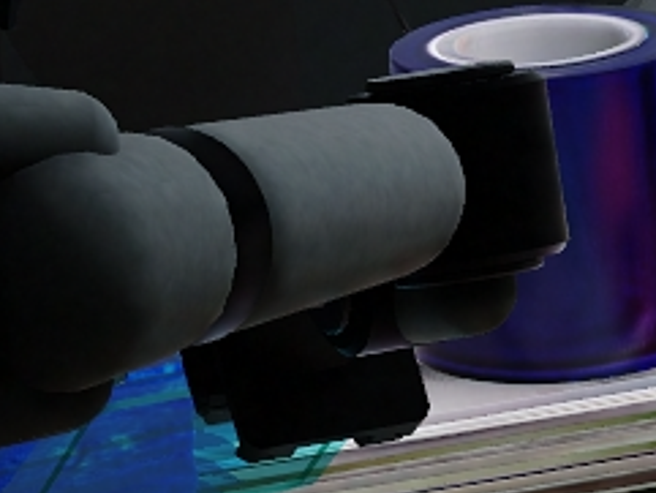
Prompt: Depth of the spot at pixel column 529, row 306 minus depth of the spot at pixel column 398, row 99?
Response: 0.81 m

Prompt: Depth of the spot at pixel column 559, row 265 minus depth of the spot at pixel column 140, row 257?
Response: 0.98 m

Prompt: Depth of the spot at pixel column 589, row 249 minus depth of the spot at pixel column 328, row 123?
Response: 0.85 m

